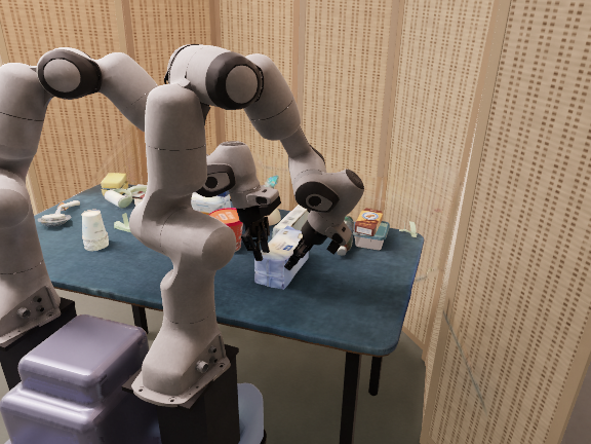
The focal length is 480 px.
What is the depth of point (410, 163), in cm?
218.0
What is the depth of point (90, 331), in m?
1.163
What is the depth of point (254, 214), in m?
1.334
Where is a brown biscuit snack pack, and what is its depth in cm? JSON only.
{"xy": [364, 224], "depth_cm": 166.6}
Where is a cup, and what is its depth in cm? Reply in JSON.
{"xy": [90, 229], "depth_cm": 151.9}
